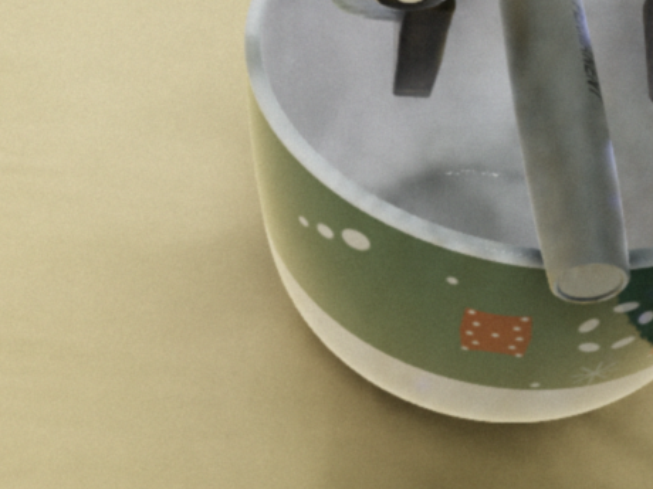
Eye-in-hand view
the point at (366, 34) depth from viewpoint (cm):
23.1
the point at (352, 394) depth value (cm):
22.3
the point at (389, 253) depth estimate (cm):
15.0
